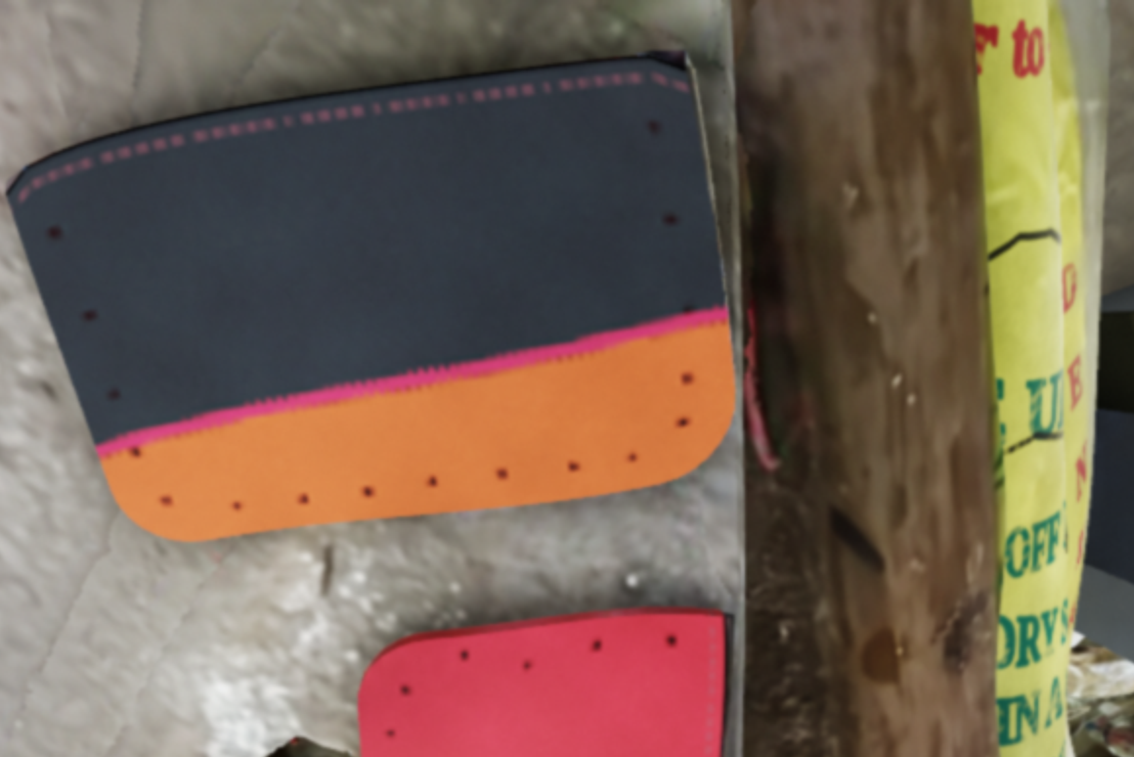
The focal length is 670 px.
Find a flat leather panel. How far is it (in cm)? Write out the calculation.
Location: (343, 233)
Opposite edges: (58, 345), (723, 260)
Span in the image = sqrt((723 - 58)^2 + (345 - 260)^2) = 670 px
True span ≈ 11.1 cm
Depth = focal length * true span / span in the image = 670 * 11.1 / 670 = 11.1 cm
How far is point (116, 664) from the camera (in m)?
0.132
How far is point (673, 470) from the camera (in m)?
0.120
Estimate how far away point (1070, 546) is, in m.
0.257
